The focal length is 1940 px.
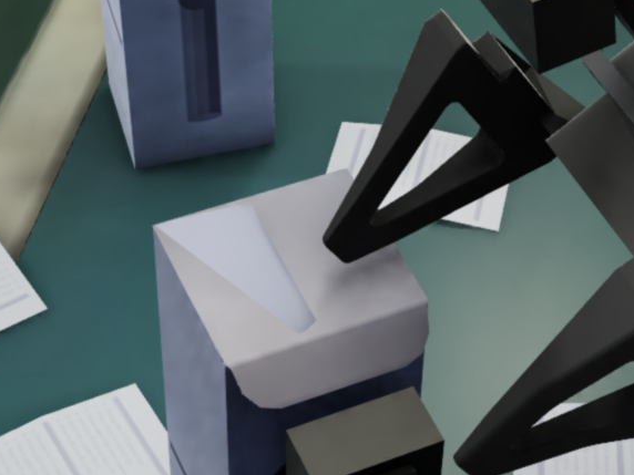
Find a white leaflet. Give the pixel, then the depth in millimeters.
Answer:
(63,473), 776 millimeters

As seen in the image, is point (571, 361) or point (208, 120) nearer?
point (571, 361)

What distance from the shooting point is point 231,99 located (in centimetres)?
89.0

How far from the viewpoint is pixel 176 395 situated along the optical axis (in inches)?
25.93

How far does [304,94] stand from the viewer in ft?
3.093

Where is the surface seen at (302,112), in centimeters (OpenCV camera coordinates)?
(-0.7, -6.0, 93.4)

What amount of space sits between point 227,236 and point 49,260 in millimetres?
268

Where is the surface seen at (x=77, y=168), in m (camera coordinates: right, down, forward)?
(-0.112, -0.032, 0.906)

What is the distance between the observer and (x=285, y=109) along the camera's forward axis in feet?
3.069

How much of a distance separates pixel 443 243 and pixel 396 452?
0.303 metres

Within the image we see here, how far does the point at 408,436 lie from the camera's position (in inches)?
22.84

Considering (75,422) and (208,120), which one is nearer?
(75,422)

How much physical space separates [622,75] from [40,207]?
1.357ft

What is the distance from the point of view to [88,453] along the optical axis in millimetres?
783

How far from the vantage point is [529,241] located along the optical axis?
87.1 cm

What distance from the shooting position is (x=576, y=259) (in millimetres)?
863
